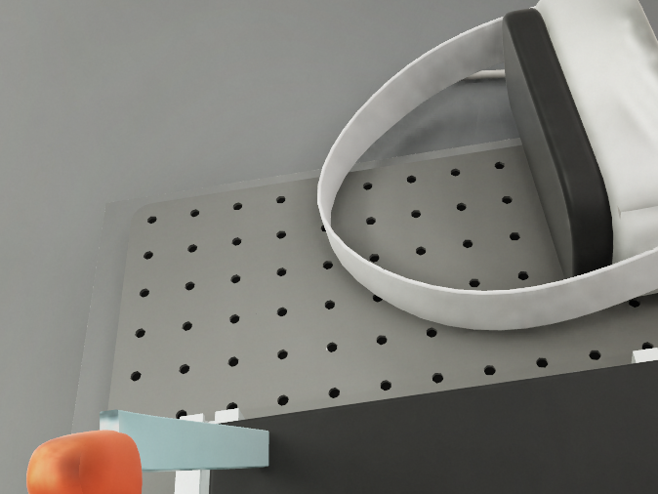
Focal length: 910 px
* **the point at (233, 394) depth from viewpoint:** 45.8 centimeters
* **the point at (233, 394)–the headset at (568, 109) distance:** 21.5 centimeters
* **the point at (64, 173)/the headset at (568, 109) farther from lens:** the point at (64, 173)
